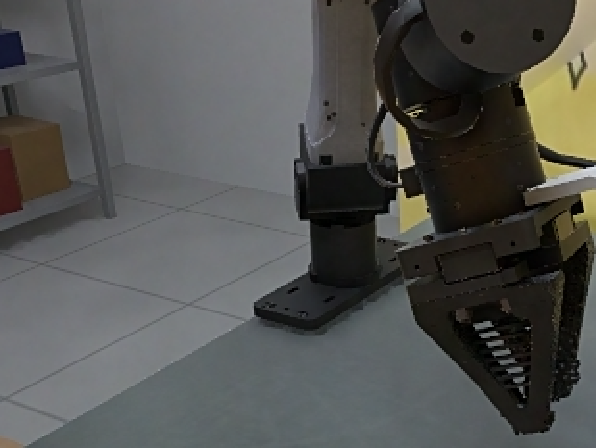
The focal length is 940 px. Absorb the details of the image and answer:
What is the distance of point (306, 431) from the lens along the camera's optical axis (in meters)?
0.678

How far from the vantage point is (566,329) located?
17.88 inches

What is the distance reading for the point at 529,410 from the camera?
16.26 inches

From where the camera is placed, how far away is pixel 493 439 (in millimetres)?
647

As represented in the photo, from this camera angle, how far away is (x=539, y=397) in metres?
0.409

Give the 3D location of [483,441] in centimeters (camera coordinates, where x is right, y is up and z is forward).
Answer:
(13.0, -15.4, 64.6)

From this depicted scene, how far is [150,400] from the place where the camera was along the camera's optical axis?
2.424 feet

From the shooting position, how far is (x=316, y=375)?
2.482 ft

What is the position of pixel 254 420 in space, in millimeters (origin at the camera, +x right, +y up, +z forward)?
(-32, -145, 700)

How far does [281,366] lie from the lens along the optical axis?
0.776 m

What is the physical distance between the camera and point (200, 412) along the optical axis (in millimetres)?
717
